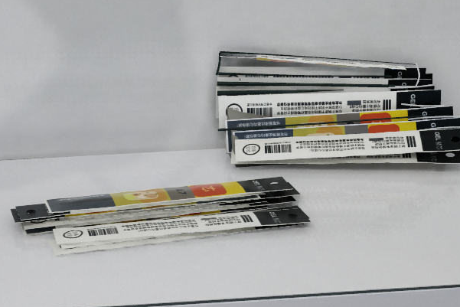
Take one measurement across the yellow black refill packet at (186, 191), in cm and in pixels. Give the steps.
Actual size ~ 17.7 cm
Opposite edges: (46, 206), (287, 182)
Apparent size = sqrt((287 - 46)**2 + (206 - 182)**2) = 242 px
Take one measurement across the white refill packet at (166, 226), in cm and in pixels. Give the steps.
Actual size ~ 17.6 cm
Opposite edges: (55, 236), (305, 214)
Apparent size = sqrt((305 - 55)**2 + (236 - 214)**2) = 251 px
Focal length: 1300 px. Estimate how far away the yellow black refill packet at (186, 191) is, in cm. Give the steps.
Distance = focal length * actual size / apparent size = 1300 * 17.7 / 242 = 95.1 cm
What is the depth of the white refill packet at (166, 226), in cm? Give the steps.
Distance = focal length * actual size / apparent size = 1300 * 17.6 / 251 = 91.2 cm
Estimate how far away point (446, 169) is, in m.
1.00
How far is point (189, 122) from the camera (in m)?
1.05
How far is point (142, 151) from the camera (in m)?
1.06
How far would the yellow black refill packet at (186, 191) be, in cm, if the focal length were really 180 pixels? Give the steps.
Distance = focal length * actual size / apparent size = 180 * 17.7 / 242 = 13.2 cm
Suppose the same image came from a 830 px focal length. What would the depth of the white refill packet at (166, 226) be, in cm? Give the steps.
Distance = focal length * actual size / apparent size = 830 * 17.6 / 251 = 58.2 cm
